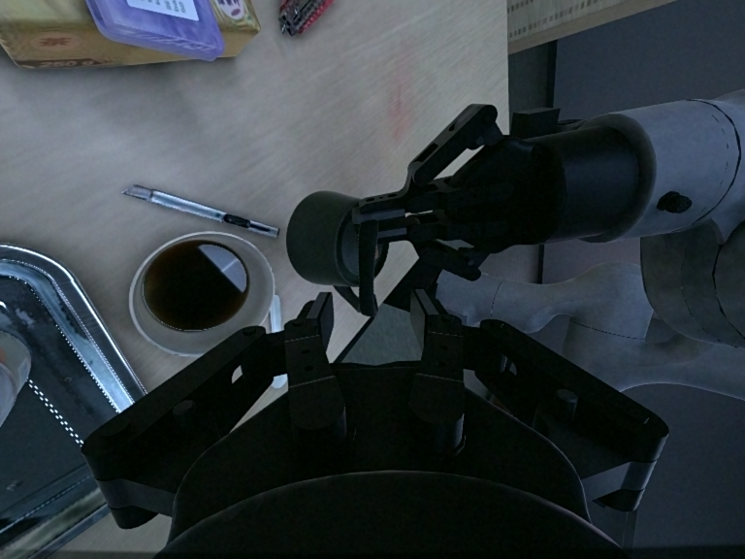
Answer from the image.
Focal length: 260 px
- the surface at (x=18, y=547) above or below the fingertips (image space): below
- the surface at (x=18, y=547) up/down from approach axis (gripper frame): down 221 mm
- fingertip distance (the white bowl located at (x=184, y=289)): 214 mm
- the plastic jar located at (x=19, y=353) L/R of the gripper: left
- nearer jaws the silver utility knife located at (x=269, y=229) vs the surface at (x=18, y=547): the silver utility knife located at (x=269, y=229)
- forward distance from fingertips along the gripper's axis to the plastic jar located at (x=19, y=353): 31 mm
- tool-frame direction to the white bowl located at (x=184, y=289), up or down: down
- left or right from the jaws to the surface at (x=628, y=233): right
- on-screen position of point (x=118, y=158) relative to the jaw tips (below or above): above
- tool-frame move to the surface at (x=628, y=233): right 169 mm, then up 39 mm, then forward 31 mm
